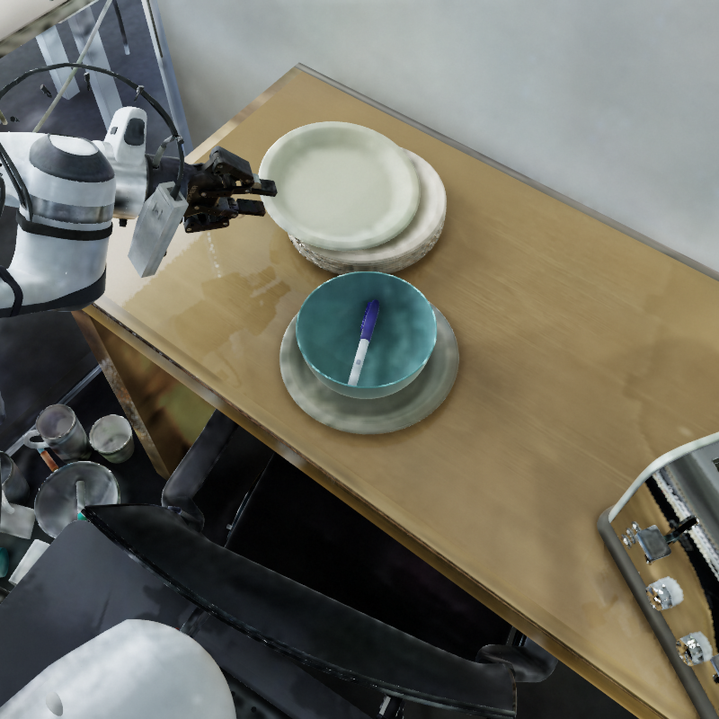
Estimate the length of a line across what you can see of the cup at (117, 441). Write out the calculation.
Physical size ≈ 11.1 cm
Opposite edges: (97, 421), (131, 455)
Size in the image = √((131 - 97)² + (455 - 421)²) = 48 px
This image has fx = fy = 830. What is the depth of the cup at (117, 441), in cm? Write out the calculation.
Distance from the camera = focal length · physical size / size in the image = 830 · 11.1 / 48 = 191.9 cm
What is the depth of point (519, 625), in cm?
92.0
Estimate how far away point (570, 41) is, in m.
1.047
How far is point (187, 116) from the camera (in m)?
1.813
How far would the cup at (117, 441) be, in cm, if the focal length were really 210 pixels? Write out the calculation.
Distance from the camera = focal length · physical size / size in the image = 210 · 11.1 / 48 = 48.6 cm
